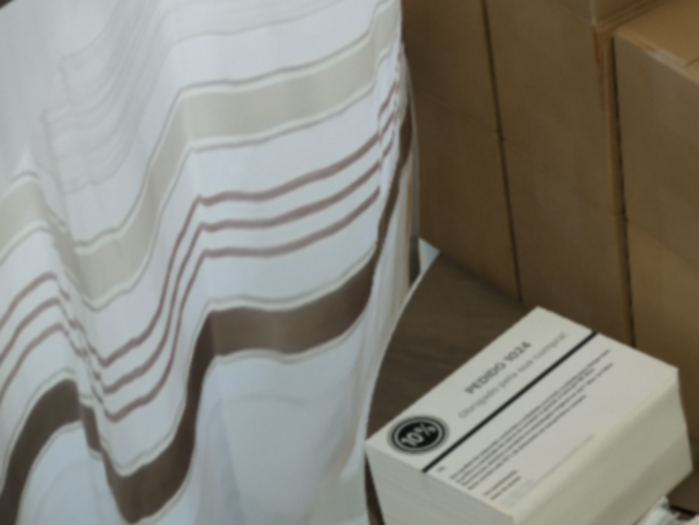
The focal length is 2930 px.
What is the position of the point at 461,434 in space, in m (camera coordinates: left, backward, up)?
(-0.062, -1.610, -0.094)

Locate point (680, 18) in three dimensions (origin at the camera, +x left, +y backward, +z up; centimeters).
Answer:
(-17.8, -158.1, 13.1)

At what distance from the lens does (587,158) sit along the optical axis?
65.30 inches

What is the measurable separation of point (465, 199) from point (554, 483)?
0.944 ft

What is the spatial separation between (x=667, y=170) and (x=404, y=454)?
211 millimetres

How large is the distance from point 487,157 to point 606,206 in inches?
4.82

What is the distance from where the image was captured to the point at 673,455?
1654 mm

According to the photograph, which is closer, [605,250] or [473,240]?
[605,250]

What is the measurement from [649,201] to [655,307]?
0.243 feet

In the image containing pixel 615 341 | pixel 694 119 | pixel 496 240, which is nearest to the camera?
pixel 694 119

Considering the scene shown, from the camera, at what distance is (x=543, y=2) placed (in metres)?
1.623

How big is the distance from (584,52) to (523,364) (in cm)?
18.0

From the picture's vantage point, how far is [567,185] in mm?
1694

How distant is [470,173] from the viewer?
1.791 metres

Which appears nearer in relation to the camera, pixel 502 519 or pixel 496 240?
pixel 502 519

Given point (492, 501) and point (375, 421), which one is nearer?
point (492, 501)

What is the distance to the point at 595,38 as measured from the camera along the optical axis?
1.591 m

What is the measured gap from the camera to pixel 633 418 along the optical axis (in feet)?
5.285

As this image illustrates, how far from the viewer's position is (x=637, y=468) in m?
1.630

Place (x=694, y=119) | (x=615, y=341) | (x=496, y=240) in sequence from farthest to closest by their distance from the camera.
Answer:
(x=496, y=240)
(x=615, y=341)
(x=694, y=119)

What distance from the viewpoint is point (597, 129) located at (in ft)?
5.360

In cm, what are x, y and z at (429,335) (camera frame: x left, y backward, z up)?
(-4.9, -180.6, -4.5)

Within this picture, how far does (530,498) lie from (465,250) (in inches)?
12.25
